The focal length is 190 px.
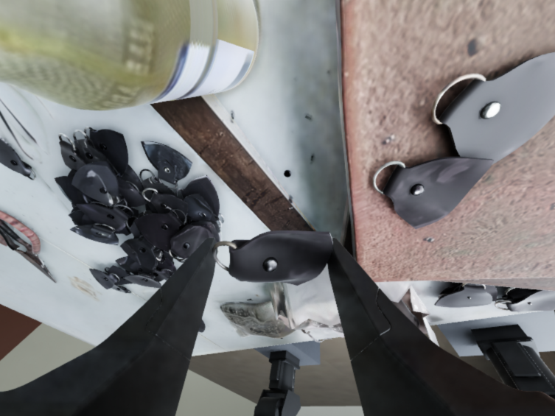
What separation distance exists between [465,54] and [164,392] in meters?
0.201

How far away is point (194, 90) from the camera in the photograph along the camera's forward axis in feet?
0.355

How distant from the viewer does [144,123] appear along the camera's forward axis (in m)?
0.212

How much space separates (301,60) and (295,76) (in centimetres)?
1.2

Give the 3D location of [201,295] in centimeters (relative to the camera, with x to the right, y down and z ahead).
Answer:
(-3.7, 4.3, 9.2)

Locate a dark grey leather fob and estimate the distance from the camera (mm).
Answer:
(4, 157), 277 mm

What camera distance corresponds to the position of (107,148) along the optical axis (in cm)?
23.1

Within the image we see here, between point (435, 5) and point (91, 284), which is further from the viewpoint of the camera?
point (91, 284)

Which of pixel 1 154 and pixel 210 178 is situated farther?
pixel 1 154

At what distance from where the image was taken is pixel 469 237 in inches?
6.01

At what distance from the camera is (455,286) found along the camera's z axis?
0.262m

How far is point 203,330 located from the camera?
0.502 m

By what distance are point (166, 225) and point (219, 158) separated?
117 mm

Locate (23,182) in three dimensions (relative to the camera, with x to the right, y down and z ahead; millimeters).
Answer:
(-416, -41, 308)

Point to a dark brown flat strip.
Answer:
[220, 132]

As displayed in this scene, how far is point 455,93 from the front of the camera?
105mm

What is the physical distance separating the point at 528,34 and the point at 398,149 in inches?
2.67

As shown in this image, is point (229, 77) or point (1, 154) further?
point (1, 154)

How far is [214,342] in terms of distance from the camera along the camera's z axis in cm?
57.4
